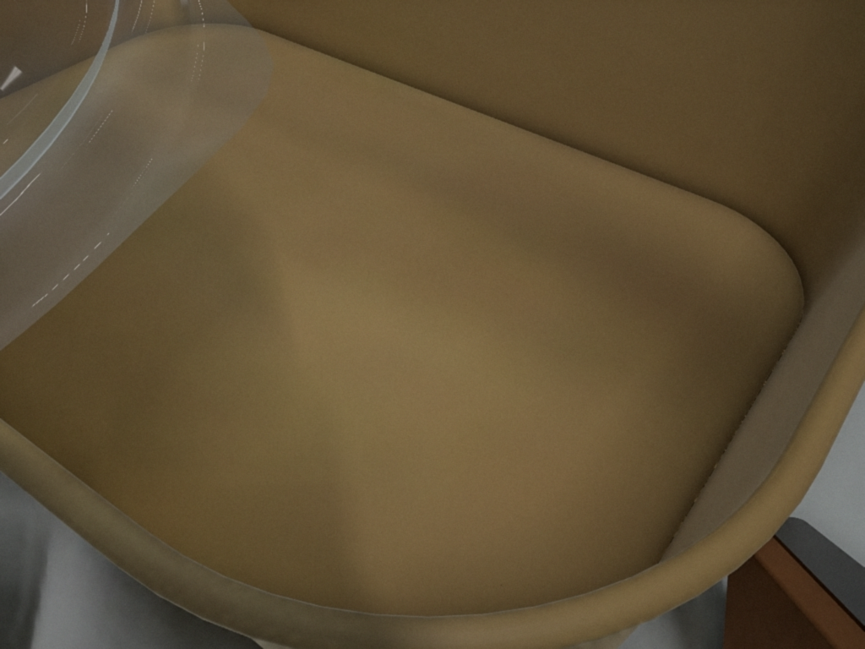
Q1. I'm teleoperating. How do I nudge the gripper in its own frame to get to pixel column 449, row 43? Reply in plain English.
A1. The fingertips will meet pixel column 449, row 43 after a gripper-frame move of 0.010 m right, 0.065 m up and 0.089 m forward.

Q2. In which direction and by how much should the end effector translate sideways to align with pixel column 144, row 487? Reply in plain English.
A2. For the fingers to line up with pixel column 144, row 487, the hand should shift 0.027 m left.

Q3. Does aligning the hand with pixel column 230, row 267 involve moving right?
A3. No.

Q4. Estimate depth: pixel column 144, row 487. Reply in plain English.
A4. Pixel column 144, row 487 sits 0.095 m from the camera.

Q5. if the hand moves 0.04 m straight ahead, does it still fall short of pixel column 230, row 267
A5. Yes.

